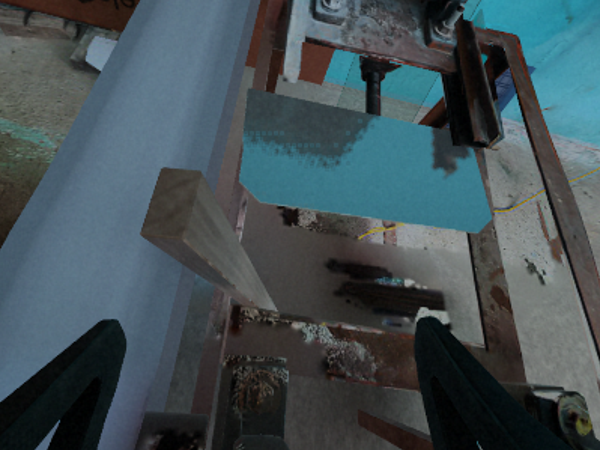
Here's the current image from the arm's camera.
- Is the reflective rectangular sheet at (300, 154) less than 20 centimeters away from where the picture was taken? Return a boolean.
- False
- The spot at (474, 395) vs the brown wooden stick at (179, 225): is the first one nearer the camera? Return a boolean.
- True
- I'd like to know which is nearer the camera: the spot at (423, 354) or the spot at (163, 294).
- The spot at (423, 354)
- Looking at this photo, what's the depth of the spot at (278, 182) in centimetres?
- About 39.6 centimeters
